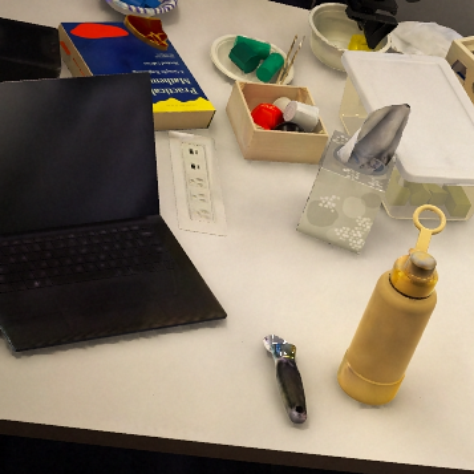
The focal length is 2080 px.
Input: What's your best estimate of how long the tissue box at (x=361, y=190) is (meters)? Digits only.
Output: 0.24
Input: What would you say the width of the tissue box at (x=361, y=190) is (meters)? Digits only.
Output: 0.11
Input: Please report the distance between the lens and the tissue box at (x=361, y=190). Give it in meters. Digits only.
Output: 3.21
